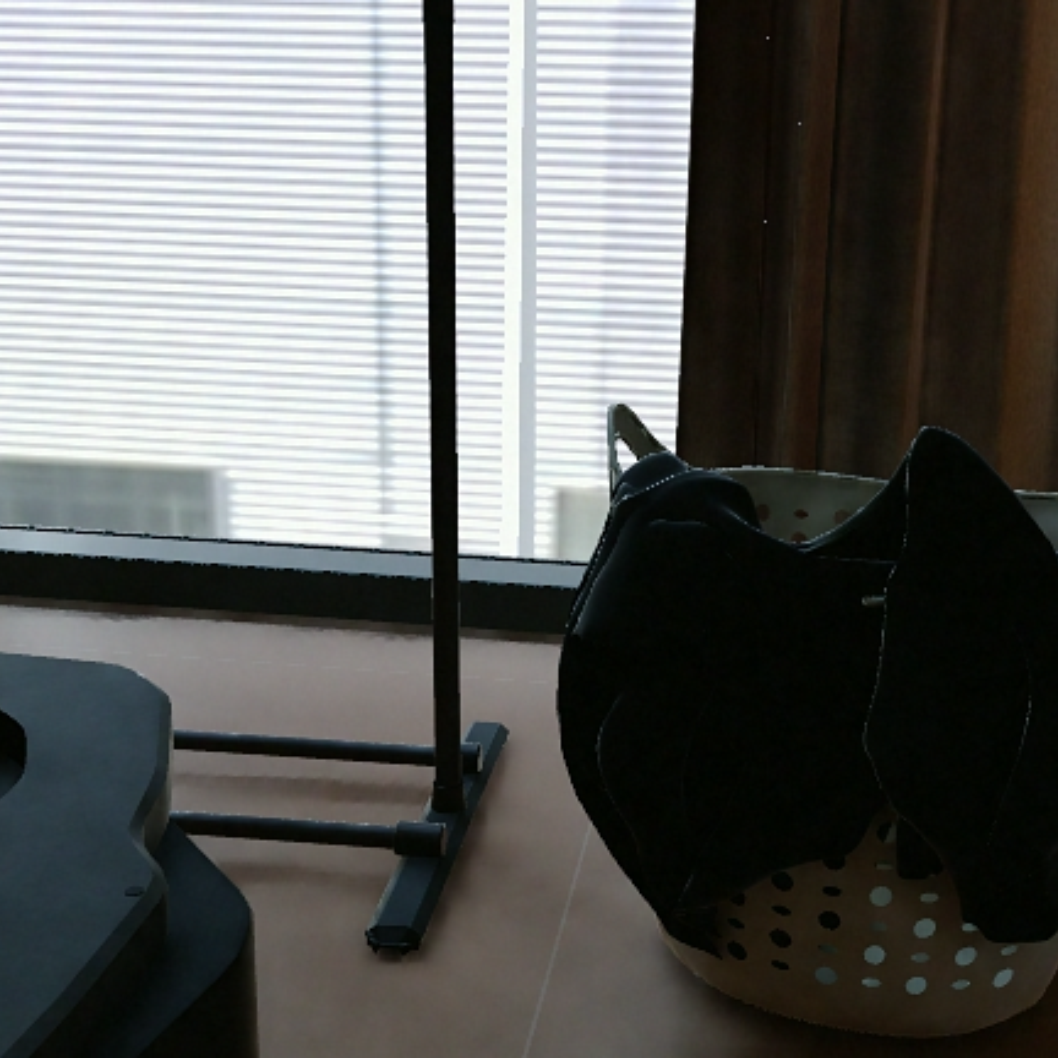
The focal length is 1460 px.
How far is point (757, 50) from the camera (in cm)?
135.7
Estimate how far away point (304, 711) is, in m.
1.433
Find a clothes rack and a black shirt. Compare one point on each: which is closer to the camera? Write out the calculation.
Clothes rack: at (481, 748), depth: about 127.0 cm
Black shirt: at (772, 806), depth: about 85.6 cm
Compare the depths: 85.6 < 127.0
Closer to the camera: black shirt
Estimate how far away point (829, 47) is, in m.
1.297
